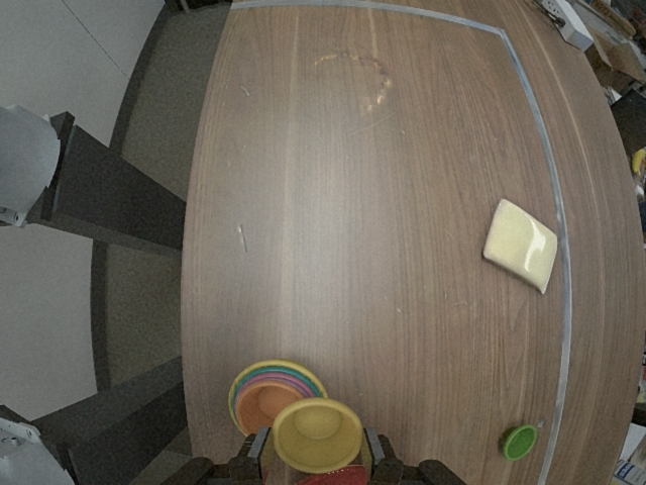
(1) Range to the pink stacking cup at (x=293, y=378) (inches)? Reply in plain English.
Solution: Looking through the camera, the pink stacking cup at (x=293, y=378) is about 8.3 inches away.
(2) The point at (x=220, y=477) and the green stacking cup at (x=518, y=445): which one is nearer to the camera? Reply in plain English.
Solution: Looking at the point at (x=220, y=477) and the green stacking cup at (x=518, y=445), what sits nearer the lens is the point at (x=220, y=477).
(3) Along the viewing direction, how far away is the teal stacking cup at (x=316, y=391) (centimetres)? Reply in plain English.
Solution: The teal stacking cup at (x=316, y=391) lies at roughly 21.3 centimetres from the camera.
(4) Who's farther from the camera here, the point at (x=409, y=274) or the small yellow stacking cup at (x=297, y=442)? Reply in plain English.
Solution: For the point at (x=409, y=274) versus the small yellow stacking cup at (x=297, y=442), the deeper object is the point at (x=409, y=274).
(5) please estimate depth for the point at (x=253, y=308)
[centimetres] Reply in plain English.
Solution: Looking through the camera, the point at (x=253, y=308) is about 27.6 centimetres away.
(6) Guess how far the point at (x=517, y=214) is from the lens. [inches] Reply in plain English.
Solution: The depth of the point at (x=517, y=214) is 11.0 inches.
